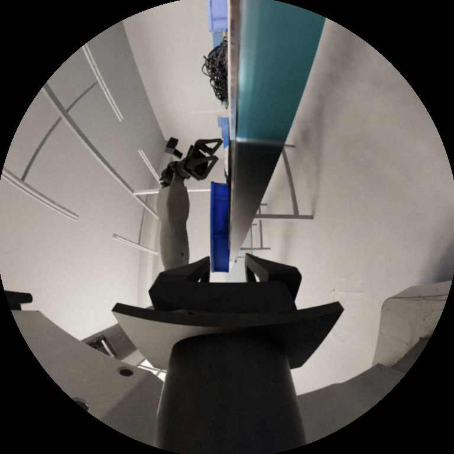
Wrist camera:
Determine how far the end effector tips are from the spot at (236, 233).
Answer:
The fingertips are 4.5 inches from the spot at (236, 233).
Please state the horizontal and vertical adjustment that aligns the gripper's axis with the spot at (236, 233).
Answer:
The in-plane displacement from the gripper axis to the spot at (236, 233) amounts to 0.6 inches right and 0.6 inches down.
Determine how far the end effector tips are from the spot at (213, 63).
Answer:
The fingertips are 15.2 inches from the spot at (213, 63).
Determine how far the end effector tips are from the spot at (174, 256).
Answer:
The fingertips are 15.1 inches from the spot at (174, 256).
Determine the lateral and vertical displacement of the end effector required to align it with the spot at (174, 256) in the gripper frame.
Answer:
The in-plane displacement from the gripper axis to the spot at (174, 256) amounts to 6.7 inches left and 6.7 inches down.
